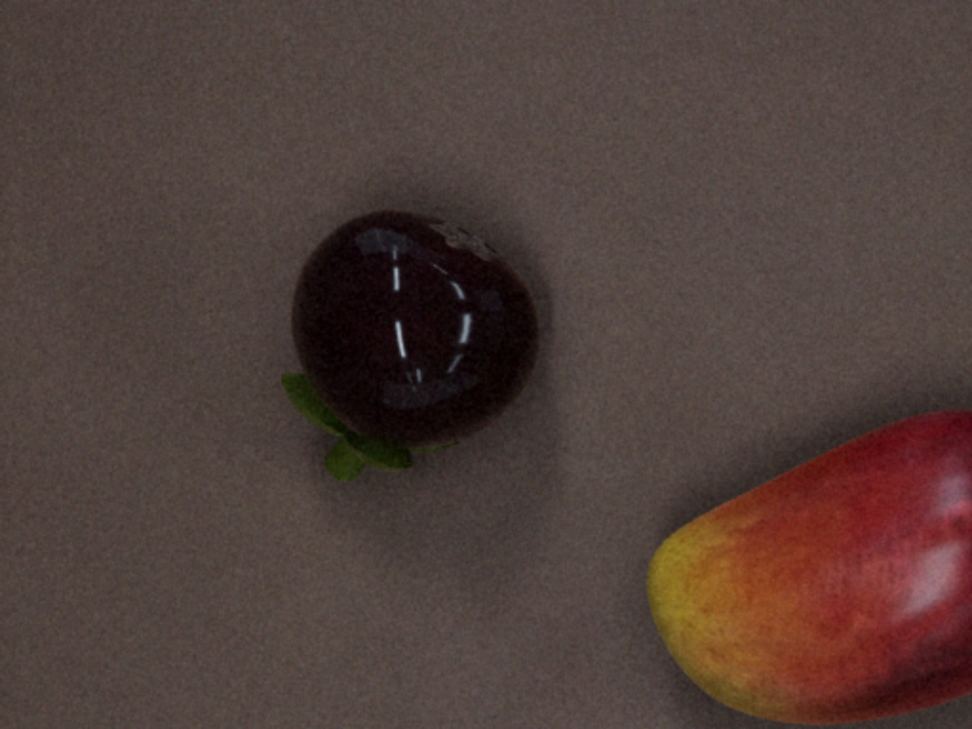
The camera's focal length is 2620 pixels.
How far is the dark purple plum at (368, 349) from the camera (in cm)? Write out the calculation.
Physical span ≈ 6.7 cm
Edge pixels: (285, 391), (518, 274)
Apparent span = √((518 - 285)² + (391 - 274)²) = 261 px
Distance from the camera = focal length · physical span / apparent span = 2620 · 6.7 / 261 = 67.3 cm
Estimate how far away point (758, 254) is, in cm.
68.3
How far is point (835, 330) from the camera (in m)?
0.679
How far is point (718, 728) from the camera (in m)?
0.668
